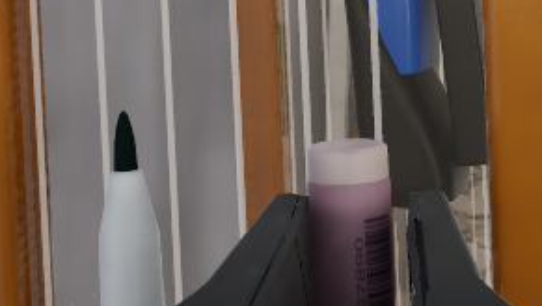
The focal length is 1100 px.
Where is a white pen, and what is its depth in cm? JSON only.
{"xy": [135, 260], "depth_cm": 15.3}
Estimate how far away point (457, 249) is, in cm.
11.7
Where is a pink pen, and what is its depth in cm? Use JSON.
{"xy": [360, 282], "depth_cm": 13.8}
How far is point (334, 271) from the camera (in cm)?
13.8
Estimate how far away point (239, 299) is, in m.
0.101
